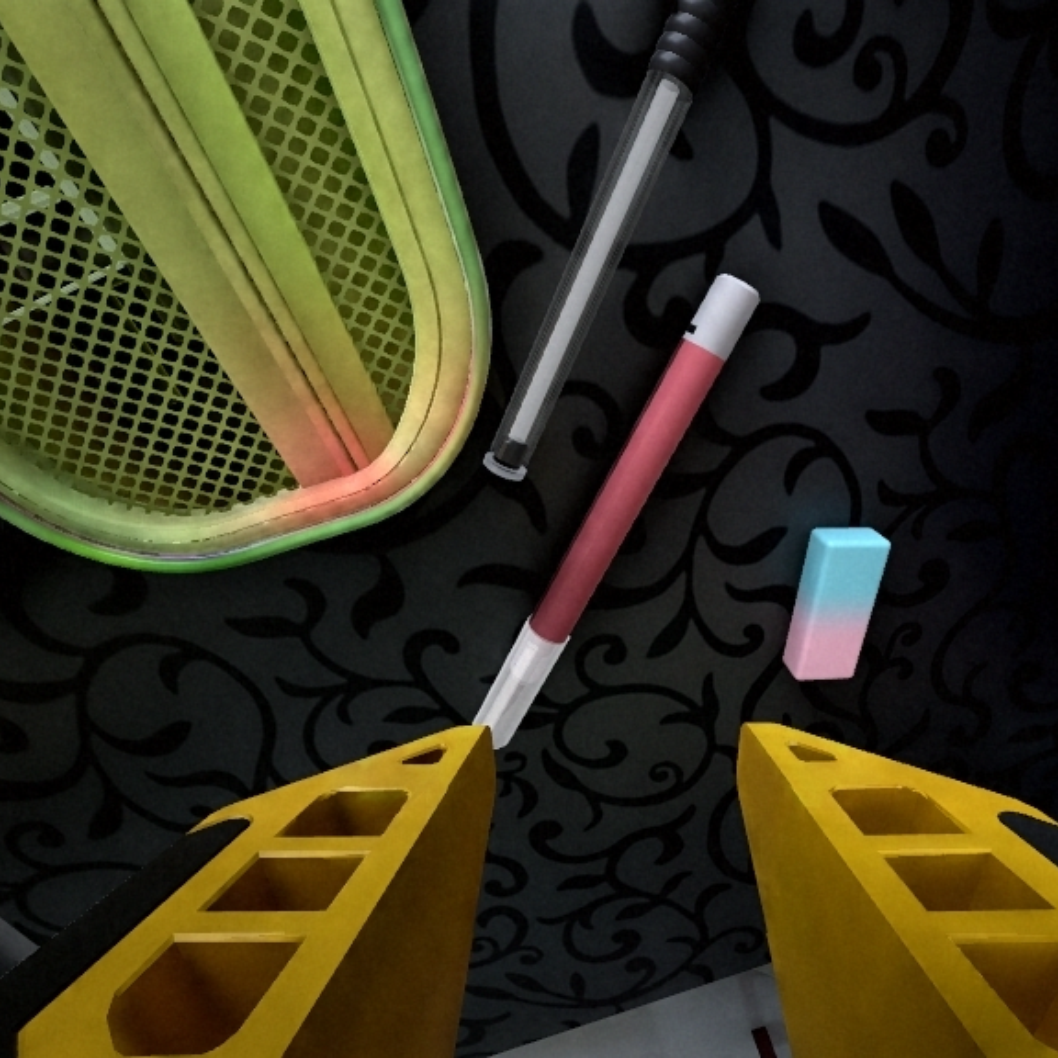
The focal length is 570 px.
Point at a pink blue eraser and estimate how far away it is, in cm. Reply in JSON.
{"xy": [812, 636], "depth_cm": 16.8}
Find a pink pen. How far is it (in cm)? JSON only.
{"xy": [649, 447], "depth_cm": 13.7}
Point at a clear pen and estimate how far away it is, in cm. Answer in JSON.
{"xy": [522, 419], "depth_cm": 13.1}
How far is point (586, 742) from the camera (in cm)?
18.9
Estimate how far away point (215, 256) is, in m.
0.092
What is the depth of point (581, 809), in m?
0.201
